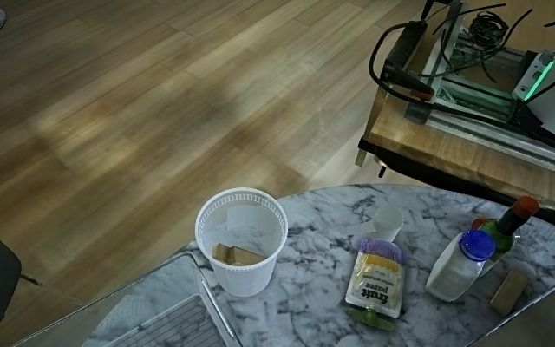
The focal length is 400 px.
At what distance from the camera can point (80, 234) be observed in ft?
4.82

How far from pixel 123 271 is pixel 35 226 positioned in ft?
1.29

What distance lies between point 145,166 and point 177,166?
0.431ft

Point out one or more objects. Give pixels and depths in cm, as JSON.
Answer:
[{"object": "translucent plastic tub", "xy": [258, 216], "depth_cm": 57.9}, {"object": "white bottle", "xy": [446, 276], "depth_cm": 54.6}, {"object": "white plastic scoop", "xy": [384, 218], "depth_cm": 63.0}, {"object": "fruit puree pouch", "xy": [378, 262], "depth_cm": 60.9}]

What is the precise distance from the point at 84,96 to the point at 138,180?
1.950ft

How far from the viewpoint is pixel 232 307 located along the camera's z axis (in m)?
0.59

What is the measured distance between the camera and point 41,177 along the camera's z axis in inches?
63.53

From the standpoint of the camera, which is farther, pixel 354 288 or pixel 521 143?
pixel 521 143

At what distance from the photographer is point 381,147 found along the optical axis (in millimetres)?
764

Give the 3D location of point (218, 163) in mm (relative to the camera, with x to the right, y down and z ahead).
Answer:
(-249, -42, 1693)

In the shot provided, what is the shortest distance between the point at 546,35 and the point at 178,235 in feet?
4.14

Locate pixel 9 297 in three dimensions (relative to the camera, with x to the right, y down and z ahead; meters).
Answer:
(-0.581, 0.269, 0.873)

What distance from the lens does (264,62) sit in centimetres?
211.2

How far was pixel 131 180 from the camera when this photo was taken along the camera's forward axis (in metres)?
1.62

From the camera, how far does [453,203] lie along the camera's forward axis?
713mm

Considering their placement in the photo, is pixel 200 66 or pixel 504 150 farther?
pixel 200 66

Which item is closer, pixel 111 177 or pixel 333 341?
pixel 333 341

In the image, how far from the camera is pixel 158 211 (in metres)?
1.54
